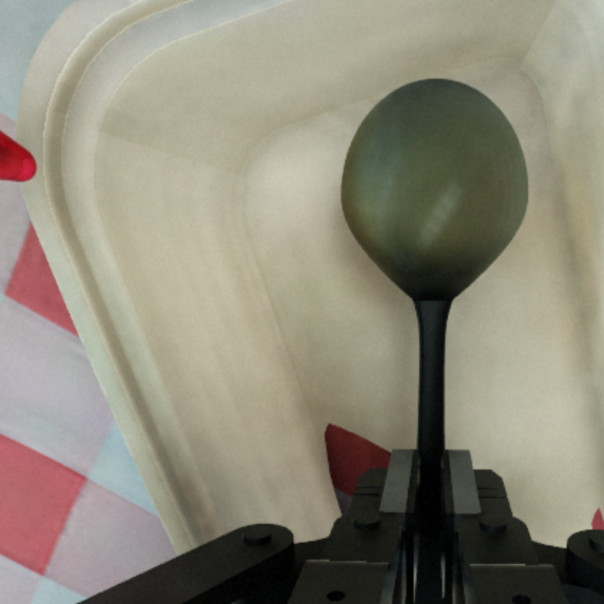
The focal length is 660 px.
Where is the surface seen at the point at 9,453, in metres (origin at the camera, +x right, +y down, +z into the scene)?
(-0.083, 0.047, 0.202)

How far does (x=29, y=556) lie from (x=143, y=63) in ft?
0.50

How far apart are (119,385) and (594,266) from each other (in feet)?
0.35

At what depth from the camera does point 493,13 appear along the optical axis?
0.14 meters

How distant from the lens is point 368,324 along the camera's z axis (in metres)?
0.17

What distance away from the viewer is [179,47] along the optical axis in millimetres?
130

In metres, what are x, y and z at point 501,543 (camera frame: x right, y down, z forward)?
(0.033, 0.040, 0.099)

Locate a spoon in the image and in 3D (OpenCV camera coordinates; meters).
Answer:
(437, 176), at (0.027, -0.022, 0.131)

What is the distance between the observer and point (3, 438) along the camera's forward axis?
0.20 meters

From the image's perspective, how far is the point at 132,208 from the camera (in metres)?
0.14

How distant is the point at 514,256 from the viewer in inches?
6.45

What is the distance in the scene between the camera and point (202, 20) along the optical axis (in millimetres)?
127

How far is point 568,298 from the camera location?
16.2cm
